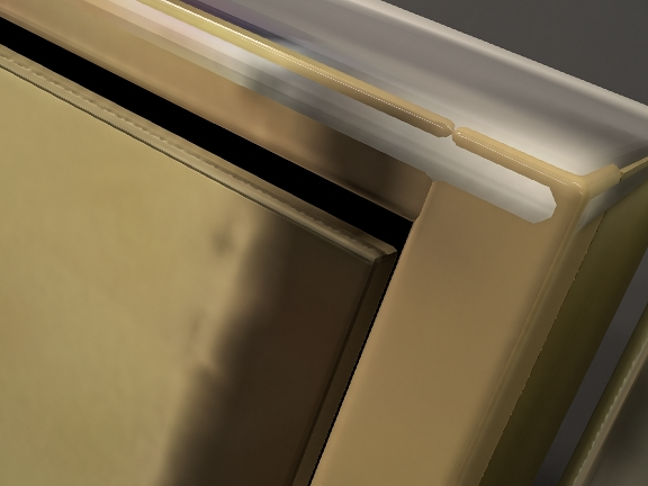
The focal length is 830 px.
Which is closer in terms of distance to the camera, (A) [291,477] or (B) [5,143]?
(A) [291,477]

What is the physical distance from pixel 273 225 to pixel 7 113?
68mm

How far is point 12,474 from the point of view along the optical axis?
188 millimetres

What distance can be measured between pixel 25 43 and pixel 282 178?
0.294ft

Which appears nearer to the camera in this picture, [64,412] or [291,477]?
[291,477]

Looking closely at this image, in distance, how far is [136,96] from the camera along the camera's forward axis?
0.217m

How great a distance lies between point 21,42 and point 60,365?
103 mm

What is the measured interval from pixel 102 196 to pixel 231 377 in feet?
0.146

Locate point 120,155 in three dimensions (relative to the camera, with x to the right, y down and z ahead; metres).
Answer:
(-0.040, -0.017, 0.163)

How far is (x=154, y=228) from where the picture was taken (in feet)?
0.528

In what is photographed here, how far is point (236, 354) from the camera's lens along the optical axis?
156 millimetres

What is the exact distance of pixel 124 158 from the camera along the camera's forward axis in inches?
6.39

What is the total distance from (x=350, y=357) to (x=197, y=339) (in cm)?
3.0

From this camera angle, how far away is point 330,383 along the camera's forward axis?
14.8 cm

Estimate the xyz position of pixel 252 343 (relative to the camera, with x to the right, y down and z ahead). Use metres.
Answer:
(-0.013, 0.019, 0.154)

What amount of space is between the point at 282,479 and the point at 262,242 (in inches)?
1.75

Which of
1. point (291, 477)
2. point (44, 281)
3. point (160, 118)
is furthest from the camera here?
point (160, 118)

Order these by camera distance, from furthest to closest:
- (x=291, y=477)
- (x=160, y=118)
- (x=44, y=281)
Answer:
(x=160, y=118) > (x=44, y=281) > (x=291, y=477)

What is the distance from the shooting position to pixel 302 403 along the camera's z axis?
0.150 metres

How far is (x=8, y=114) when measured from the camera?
17.5 centimetres

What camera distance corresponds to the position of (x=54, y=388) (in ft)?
0.587

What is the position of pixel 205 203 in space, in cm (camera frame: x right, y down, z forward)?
(-2.2, -0.7, 15.5)
